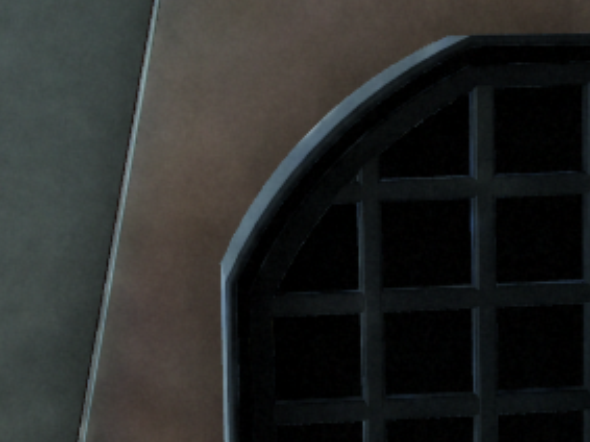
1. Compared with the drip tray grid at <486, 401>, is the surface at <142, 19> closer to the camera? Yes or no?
No
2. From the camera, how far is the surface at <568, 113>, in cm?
About 18.8 centimeters
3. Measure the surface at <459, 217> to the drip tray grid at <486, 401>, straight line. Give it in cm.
About 2.6 centimeters
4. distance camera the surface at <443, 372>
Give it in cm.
About 19.0 centimeters
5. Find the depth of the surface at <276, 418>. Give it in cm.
About 17.6 centimeters
